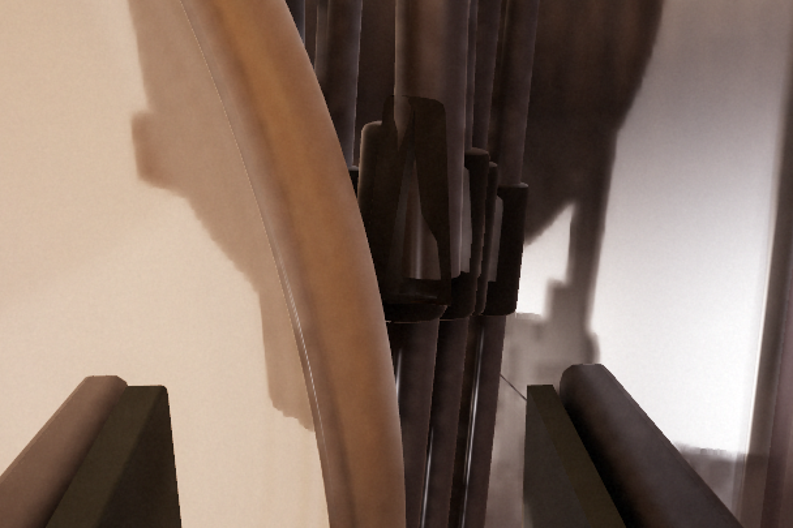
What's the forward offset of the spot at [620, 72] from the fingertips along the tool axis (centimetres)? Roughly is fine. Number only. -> 20
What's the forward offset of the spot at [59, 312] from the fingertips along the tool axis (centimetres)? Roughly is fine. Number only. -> 5
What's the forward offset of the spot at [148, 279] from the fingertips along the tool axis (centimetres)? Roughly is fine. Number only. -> 4
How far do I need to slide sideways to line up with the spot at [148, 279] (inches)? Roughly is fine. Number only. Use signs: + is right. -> -1
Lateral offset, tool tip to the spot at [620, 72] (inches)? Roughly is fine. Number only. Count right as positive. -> 3
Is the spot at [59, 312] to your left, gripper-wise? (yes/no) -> Yes.
